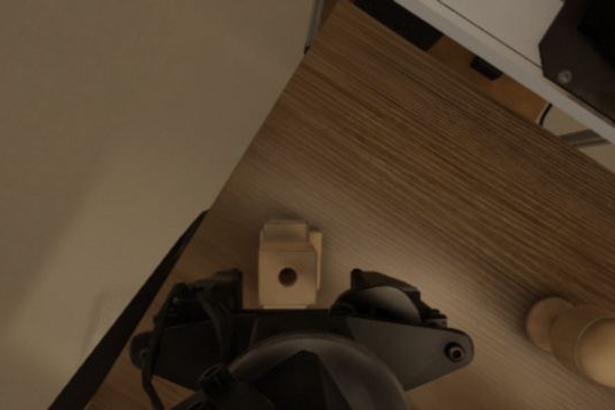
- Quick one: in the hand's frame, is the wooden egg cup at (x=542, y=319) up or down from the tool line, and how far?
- The up/down offset of the wooden egg cup at (x=542, y=319) from the tool axis, in the gripper's frame, is 49 millimetres down.
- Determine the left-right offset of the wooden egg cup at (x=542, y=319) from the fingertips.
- 187 millimetres right to line up with the wooden egg cup at (x=542, y=319).
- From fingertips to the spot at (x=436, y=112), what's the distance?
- About 199 millimetres from the spot at (x=436, y=112).
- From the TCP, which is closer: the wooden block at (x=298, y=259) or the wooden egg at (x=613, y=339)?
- Nearer: the wooden block
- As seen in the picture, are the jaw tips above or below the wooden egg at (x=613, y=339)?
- The jaw tips appear above the wooden egg at (x=613, y=339) in the picture.
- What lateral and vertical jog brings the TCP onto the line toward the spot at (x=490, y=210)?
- 151 millimetres right and 33 millimetres up.
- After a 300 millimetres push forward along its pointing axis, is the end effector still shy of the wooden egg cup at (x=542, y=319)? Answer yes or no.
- No.
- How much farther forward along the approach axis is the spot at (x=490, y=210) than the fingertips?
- Around 128 millimetres forward.
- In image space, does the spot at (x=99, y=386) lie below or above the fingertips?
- In the picture, the spot at (x=99, y=386) is below the fingertips.
